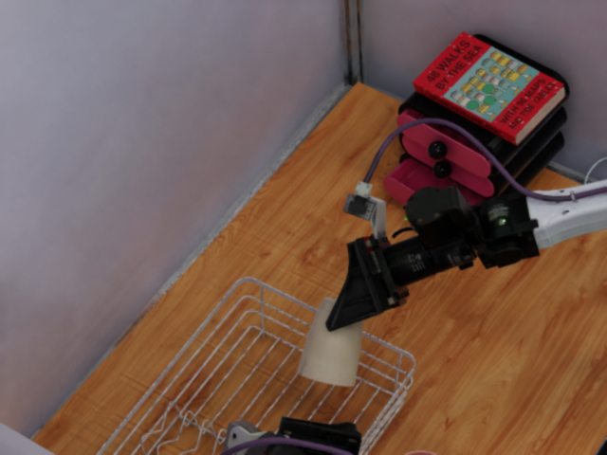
Between the white dish rack near (282, 295) and the beige cup near (322, 345), how far is it? (in m) No need to be exact.
about 0.3 metres
Between the spot at (537, 130) and the spot at (400, 353), how far is it? (in m) No need to be exact.
about 0.4 metres
Between the spot at (329, 33) and the red book near (513, 106), how far is it? (in m) No need to be exact.
about 0.4 metres
Between the spot at (350, 257) and the spot at (508, 343), how far is it? (in m) No need to be exact.
about 0.5 metres
Between the spot at (370, 35) and the spot at (77, 318), how far is it? (in m) No need to be exact.
about 0.8 metres
Could you estimate how far the white dish rack near (282, 295) is from the camera? (in m) No need to be exact.
about 2.3 metres
How far is the red book near (513, 106) from me, looking through this camera? (in m) No need to be exact.
about 2.4 metres
i need the depth for the spot at (537, 130)
(in m) No need to be exact.
about 2.4 metres
